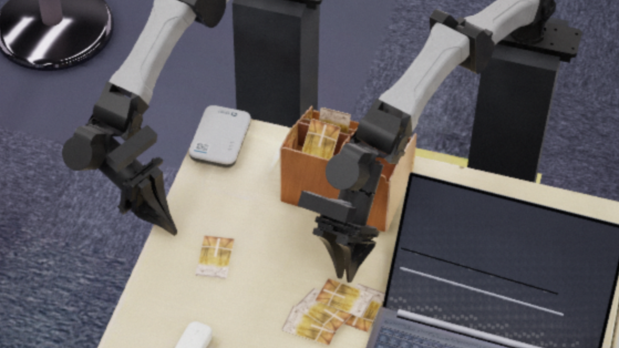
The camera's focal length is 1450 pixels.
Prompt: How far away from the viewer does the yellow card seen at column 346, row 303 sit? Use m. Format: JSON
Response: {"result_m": 2.40}

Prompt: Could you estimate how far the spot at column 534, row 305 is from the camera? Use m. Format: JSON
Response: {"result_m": 2.34}

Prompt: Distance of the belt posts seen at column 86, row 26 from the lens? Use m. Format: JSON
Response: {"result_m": 3.84}

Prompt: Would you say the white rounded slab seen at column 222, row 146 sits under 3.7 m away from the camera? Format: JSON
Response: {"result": true}

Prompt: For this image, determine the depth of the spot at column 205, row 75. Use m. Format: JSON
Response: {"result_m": 3.77}

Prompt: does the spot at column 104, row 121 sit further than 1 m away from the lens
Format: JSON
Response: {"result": true}

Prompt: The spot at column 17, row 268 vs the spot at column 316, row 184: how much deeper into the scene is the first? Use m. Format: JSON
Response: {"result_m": 0.90}

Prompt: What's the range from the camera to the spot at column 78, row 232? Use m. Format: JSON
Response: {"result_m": 3.44}

